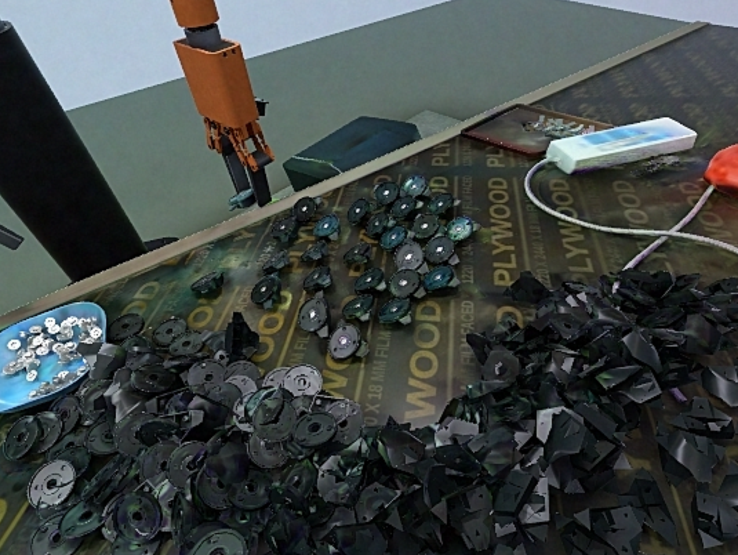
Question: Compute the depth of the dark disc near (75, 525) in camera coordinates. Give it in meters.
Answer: Roughly 0.366 m from the viewpoint.

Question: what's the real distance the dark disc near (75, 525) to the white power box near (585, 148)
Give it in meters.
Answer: They're about 0.850 m apart.

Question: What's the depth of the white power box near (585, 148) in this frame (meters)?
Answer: 0.727 m, roughly.

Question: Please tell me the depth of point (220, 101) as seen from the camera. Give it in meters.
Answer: Looks like 0.485 m.

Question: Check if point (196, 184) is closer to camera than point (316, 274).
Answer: no

